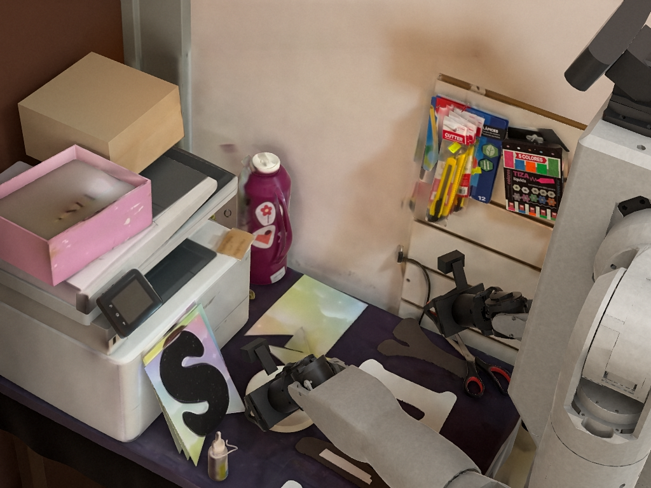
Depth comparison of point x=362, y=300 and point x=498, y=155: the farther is point x=362, y=300.
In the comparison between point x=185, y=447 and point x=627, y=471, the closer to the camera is point x=627, y=471.
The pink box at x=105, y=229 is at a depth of 1.7 m.
